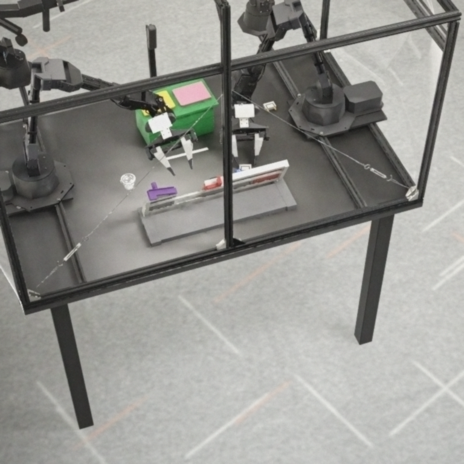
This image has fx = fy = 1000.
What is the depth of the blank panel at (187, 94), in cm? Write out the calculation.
Actual size ≈ 10.1 cm
Opposite edges: (175, 98), (206, 89)
Size in pixels = √((206 - 175)² + (98 - 89)²) = 32 px
Distance = focal length × actual size / size in pixels = 1000 × 10.1 / 32 = 315.6 cm
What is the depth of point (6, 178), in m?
2.928
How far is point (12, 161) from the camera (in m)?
3.076
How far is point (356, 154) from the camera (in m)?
3.087
